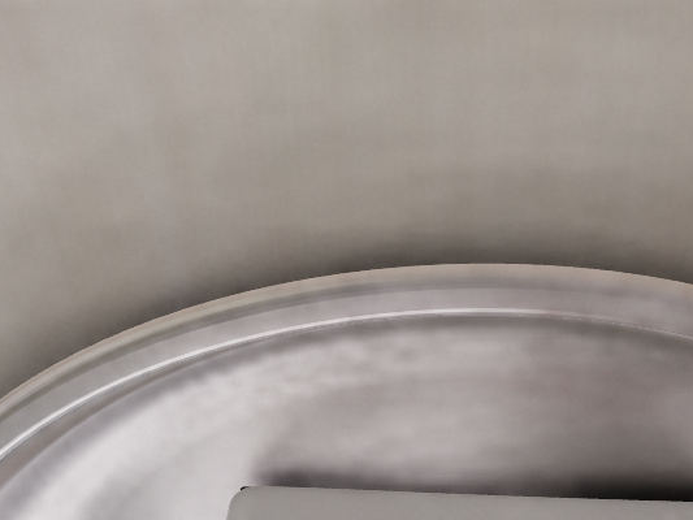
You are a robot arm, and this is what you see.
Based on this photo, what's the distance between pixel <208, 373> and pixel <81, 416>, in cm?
1.9 cm
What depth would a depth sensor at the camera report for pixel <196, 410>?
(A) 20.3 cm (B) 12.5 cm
B
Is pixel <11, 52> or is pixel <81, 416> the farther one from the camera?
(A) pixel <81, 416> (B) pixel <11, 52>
A
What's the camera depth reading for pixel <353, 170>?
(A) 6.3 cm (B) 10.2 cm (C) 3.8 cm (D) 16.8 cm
B
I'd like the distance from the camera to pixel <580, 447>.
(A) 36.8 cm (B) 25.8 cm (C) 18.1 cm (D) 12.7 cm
D
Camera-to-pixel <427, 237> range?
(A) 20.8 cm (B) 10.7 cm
B
